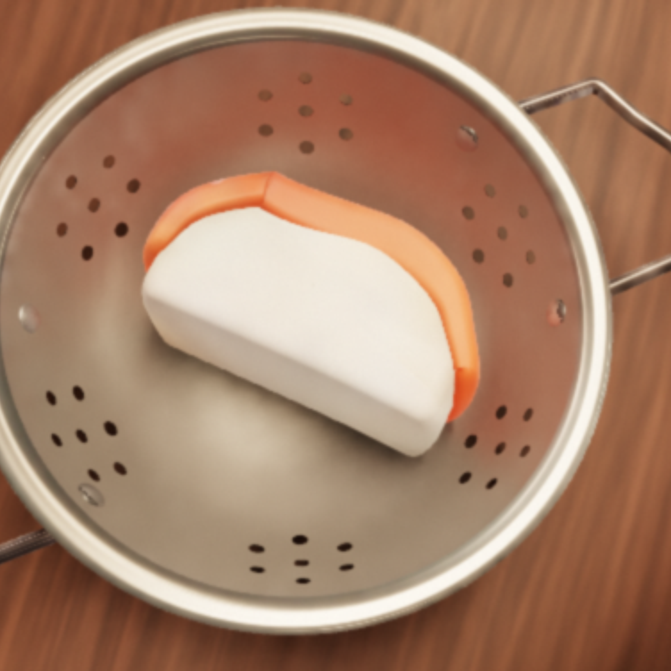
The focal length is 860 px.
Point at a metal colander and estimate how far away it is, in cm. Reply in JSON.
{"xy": [402, 161], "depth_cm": 15.3}
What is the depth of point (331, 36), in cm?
13.8
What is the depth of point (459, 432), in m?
0.151
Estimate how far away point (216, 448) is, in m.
0.150
